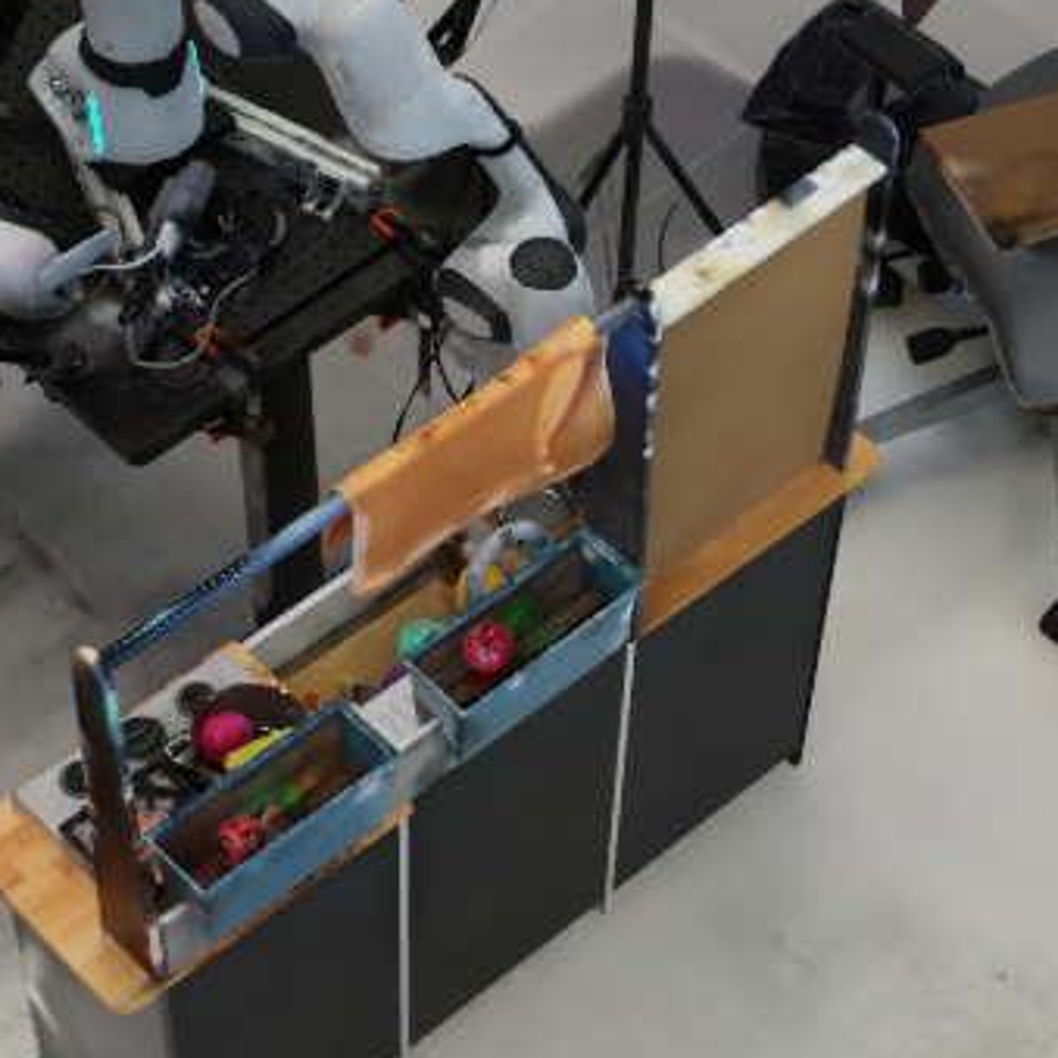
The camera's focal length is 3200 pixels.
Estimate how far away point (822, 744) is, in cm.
412.6
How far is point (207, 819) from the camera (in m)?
3.240
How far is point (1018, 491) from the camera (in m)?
4.344
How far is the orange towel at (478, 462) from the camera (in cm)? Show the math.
Physical span ≈ 32.0 cm
Edge pixels: (353, 552), (608, 371)
Apparent span = √((608 − 353)² + (552 − 371)²) = 313 px
Distance from the camera = focal length × physical span / apparent span = 3200 × 32.0 / 313 = 327.2 cm
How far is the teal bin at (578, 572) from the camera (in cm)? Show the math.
Physical span ≈ 27.6 cm
Edge pixels: (416, 720), (628, 565)
Apparent span = √((628 − 416)² + (720 − 565)²) = 263 px
Distance from the camera = focal length × physical span / apparent span = 3200 × 27.6 / 263 = 335.8 cm
